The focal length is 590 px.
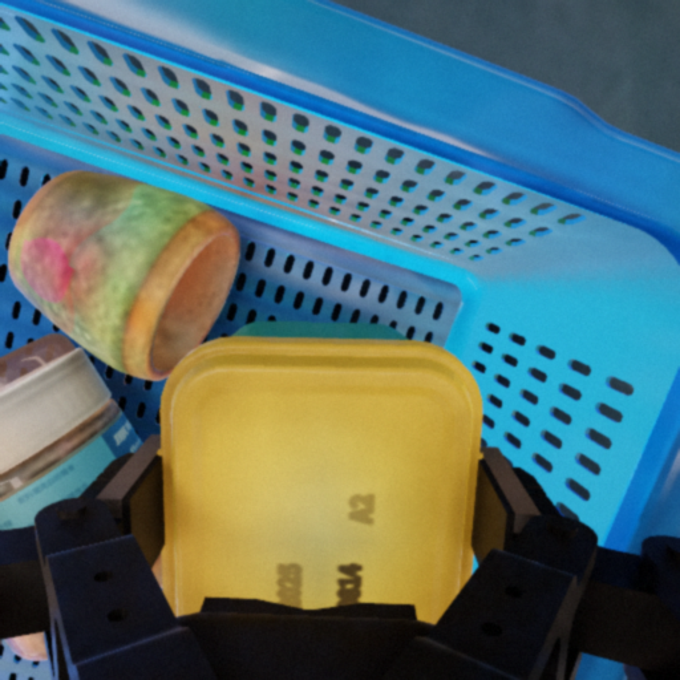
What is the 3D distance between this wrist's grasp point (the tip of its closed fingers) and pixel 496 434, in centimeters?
7.2

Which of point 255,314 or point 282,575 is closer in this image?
point 282,575

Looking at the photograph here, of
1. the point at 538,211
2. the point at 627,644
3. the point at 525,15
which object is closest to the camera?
the point at 627,644

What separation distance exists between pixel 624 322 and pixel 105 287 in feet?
0.459

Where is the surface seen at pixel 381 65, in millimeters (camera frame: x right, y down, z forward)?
(8, -53, 115)

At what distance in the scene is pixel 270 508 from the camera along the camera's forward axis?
13.4 cm

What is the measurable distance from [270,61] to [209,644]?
10.0 centimetres

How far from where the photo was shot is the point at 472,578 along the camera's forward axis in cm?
8.3

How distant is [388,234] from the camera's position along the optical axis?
206 millimetres

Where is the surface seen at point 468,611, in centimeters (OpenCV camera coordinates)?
(1.6, 3.5, 7.6)

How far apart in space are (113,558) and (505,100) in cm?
10.8

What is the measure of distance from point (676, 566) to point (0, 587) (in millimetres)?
112

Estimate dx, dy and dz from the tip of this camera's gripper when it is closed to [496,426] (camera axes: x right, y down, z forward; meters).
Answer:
(0.056, -0.005, 0.045)

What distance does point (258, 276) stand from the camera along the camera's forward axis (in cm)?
22.0

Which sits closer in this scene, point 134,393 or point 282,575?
point 282,575

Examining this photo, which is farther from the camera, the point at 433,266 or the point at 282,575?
the point at 433,266

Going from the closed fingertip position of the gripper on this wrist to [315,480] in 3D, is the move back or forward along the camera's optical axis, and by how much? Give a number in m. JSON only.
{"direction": "back", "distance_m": 0.021}

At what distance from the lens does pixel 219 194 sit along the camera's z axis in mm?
212

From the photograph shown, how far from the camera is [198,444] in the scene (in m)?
0.129

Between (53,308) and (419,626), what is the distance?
0.140 metres

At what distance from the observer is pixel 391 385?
5.04 inches

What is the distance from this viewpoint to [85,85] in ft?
0.487

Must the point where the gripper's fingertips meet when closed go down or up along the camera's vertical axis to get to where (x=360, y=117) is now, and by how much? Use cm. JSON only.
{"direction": "up", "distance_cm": 7.9}

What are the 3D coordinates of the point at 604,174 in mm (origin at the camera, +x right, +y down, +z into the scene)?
(55, -34, 122)

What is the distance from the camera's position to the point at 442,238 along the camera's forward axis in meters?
0.190

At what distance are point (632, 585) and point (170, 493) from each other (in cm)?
9.5

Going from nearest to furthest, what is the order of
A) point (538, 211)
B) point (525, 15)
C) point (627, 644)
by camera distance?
point (627, 644)
point (538, 211)
point (525, 15)
